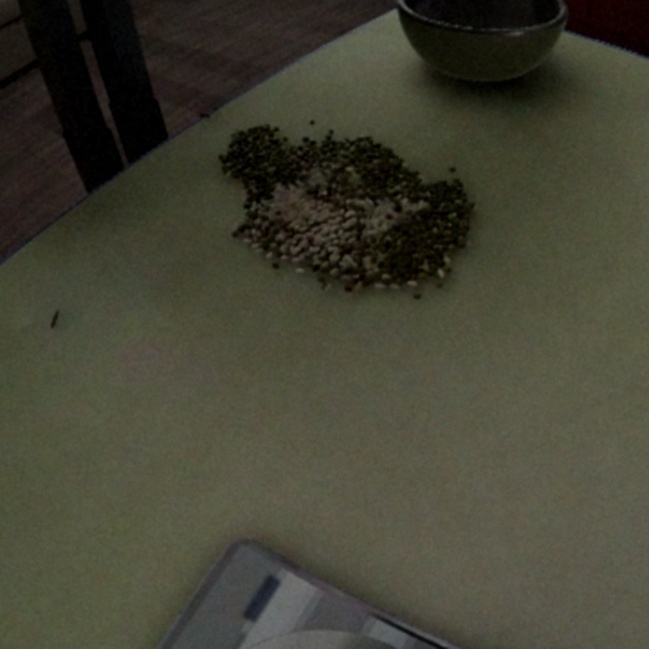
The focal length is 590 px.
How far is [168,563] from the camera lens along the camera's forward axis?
0.23 meters

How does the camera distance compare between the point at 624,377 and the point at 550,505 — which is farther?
the point at 624,377

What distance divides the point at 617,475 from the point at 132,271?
0.28m

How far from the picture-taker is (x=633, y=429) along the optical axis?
238 mm

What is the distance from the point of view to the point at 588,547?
209 millimetres

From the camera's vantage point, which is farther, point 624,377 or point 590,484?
point 624,377

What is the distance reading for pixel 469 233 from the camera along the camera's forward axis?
0.33 m

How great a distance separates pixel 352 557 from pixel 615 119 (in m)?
0.37

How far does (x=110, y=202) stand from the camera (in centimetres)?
39.0

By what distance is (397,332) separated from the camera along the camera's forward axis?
29.1cm

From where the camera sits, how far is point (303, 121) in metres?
0.42

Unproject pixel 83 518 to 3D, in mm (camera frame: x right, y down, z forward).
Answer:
(-112, 88, 246)

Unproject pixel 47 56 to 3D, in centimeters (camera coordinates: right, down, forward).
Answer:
(-40.2, -36.2, 70.8)

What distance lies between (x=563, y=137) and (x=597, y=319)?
0.559 ft

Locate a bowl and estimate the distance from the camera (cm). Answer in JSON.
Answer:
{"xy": [449, 15], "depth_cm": 47.3}

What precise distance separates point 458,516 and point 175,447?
0.427 feet

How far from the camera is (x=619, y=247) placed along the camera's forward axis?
1.011 feet

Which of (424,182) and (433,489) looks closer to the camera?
(433,489)
